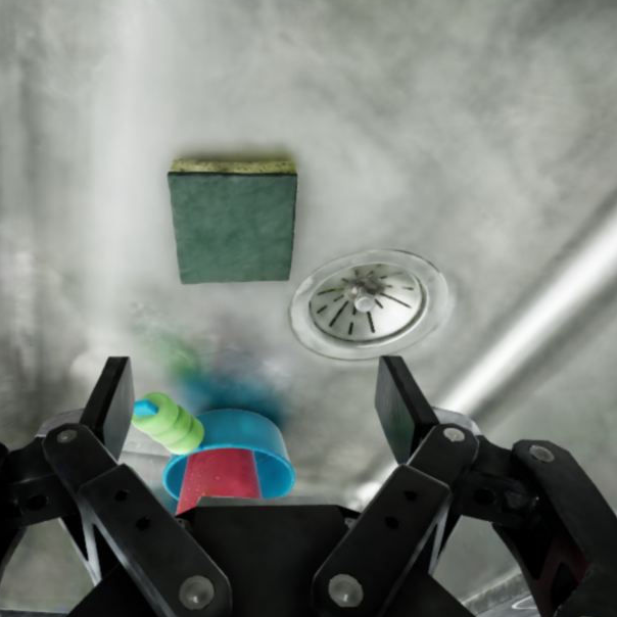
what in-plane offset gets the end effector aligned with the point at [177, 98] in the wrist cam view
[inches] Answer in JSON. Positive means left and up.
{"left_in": 1.5, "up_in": 3.5}

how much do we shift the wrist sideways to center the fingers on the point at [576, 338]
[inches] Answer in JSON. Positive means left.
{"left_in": -8.6}

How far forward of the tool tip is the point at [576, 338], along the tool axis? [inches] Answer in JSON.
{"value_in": 4.9}

